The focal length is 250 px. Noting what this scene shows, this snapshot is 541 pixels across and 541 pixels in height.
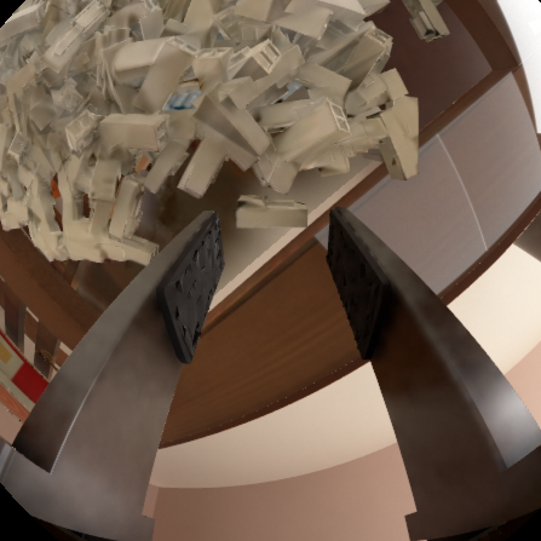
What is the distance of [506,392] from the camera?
0.71 inches

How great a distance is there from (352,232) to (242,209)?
44mm

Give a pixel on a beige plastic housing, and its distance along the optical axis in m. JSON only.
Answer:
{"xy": [249, 217], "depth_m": 0.093}

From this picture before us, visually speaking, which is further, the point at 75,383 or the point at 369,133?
the point at 369,133

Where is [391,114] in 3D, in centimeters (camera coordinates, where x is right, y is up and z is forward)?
(4.4, 5.6, 7.0)

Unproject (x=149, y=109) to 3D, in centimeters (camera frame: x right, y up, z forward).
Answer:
(-4.4, 5.6, 6.8)

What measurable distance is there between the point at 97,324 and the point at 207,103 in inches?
2.59

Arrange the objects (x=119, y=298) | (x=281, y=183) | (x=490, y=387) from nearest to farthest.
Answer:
(x=490, y=387) < (x=119, y=298) < (x=281, y=183)

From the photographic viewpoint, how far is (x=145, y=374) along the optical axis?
0.038m

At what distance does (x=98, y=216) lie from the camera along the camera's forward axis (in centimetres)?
8.9

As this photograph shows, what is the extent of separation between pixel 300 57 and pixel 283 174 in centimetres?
4.2

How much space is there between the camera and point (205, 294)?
7.1 cm

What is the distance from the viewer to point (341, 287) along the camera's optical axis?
7.4 cm

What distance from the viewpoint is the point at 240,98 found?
0.060 meters

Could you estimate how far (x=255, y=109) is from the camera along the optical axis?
0.239ft

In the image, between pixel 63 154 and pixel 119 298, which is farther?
pixel 63 154

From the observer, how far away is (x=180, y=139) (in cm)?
7.7

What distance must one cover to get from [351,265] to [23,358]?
0.355m
